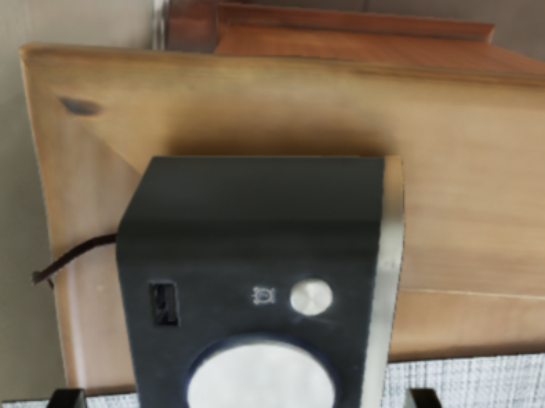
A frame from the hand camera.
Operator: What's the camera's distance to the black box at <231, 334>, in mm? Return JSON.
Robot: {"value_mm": 126}
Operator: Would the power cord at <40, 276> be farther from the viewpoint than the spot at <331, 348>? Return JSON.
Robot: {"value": true}
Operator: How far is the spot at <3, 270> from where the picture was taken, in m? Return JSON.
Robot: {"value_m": 0.306}
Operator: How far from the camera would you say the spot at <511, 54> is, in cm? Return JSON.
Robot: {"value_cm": 55.8}
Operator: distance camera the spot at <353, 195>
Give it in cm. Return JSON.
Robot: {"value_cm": 13.4}
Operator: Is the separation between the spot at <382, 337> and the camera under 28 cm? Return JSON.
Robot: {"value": true}
